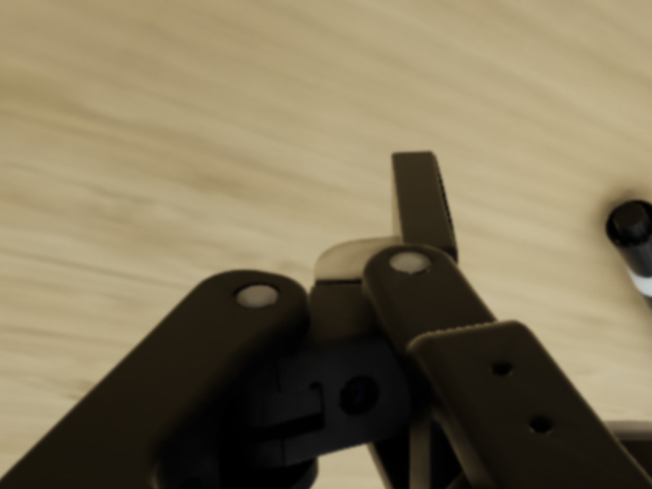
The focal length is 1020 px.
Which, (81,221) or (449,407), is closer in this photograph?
(449,407)

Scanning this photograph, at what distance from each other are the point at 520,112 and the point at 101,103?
0.377ft

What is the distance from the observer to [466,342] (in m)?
0.10

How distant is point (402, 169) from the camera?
156 mm

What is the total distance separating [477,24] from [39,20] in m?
0.10

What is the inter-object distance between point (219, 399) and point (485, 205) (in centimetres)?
20.6

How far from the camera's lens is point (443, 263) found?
122 millimetres

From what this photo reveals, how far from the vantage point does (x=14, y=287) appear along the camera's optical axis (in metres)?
0.25

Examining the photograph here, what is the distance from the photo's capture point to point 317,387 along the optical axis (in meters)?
0.12

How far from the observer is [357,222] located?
0.28 m

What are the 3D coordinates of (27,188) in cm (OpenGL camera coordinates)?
(-6.7, 1.3, -23.5)

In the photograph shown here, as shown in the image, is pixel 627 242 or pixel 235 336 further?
pixel 627 242

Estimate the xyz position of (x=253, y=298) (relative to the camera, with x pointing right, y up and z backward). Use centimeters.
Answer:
(-0.8, -0.6, -11.8)

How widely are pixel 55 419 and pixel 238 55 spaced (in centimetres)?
12.4

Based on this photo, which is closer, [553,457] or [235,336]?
[553,457]

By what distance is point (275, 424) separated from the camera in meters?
0.12

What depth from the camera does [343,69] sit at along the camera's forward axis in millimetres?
245

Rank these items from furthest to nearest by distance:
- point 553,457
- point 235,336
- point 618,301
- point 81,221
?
point 618,301 → point 81,221 → point 235,336 → point 553,457

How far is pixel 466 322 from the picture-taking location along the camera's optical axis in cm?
11.0

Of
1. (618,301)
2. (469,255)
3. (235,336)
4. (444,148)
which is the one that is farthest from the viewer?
(618,301)

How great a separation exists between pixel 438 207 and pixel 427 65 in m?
0.12

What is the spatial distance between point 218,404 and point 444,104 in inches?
6.90

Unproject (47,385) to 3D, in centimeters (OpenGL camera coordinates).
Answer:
(-7.5, -3.8, -28.2)
